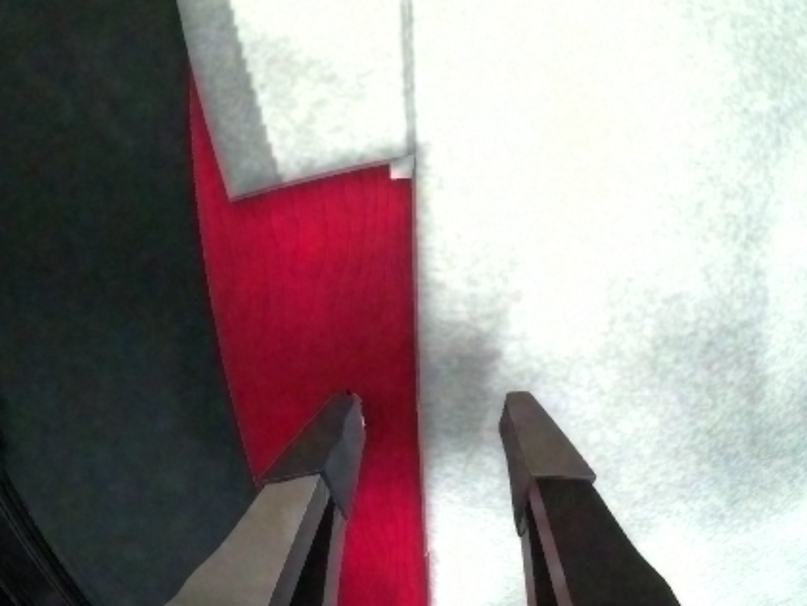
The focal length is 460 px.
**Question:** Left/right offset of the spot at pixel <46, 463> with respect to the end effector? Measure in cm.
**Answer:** I'd say 31.4 cm to the left.

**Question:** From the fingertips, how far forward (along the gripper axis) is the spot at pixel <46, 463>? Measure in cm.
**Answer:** 4.9 cm.

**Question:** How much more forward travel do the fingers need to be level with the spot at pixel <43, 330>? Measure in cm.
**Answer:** I'd say 8.7 cm.

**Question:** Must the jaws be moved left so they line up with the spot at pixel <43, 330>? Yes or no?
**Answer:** yes

